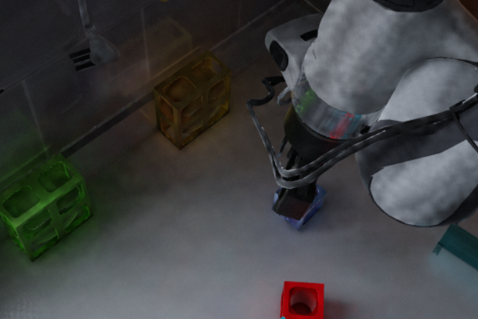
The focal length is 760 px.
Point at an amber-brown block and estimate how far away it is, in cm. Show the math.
Location: (187, 92)
Endpoints: (157, 126), (231, 70)
Apparent span = √((231 - 157)² + (126 - 70)²) = 93 px
True span ≈ 12.4 cm
Depth = focal length · true span / apparent span = 760 · 12.4 / 93 = 101.3 cm
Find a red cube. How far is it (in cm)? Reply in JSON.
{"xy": [295, 293], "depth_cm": 84.2}
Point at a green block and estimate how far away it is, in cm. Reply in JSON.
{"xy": [34, 200], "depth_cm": 82.6}
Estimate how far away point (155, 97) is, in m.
0.93
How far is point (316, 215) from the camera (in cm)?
94.0
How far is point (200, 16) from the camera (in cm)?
92.3
